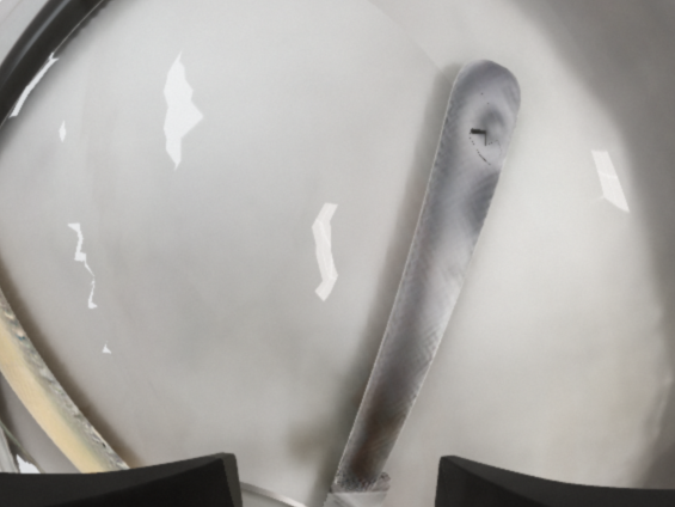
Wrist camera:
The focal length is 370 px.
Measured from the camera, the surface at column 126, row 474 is 3 centimetres away.
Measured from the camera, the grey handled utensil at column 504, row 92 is 6 centimetres away.
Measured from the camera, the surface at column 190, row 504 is 4 centimetres away.
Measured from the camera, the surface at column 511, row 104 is 6 centimetres away.
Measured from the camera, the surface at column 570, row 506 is 2 centimetres away.
